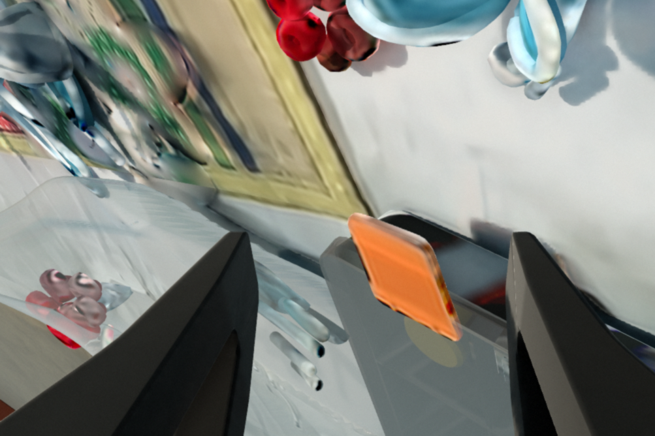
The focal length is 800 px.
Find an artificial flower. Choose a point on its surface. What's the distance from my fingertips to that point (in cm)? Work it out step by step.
Where the fingertips would meet: at (381, 260), depth ~ 12.4 cm
Artificial flower: at (25, 59), depth ~ 42.0 cm
Forward = object depth - fingertip depth = 42.0 - 12.4 = 29.6 cm
Right of the fingertips ~ -20.0 cm
Down from the fingertips ~ -8.3 cm
Straight-line distance = sqrt(forward**2 + right**2 + down**2) = sqrt(29.6**2 + (-20.0)**2 + (-8.3)**2) = 36.7 cm
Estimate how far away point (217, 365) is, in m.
0.113
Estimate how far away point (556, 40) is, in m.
0.169
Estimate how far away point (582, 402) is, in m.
0.077
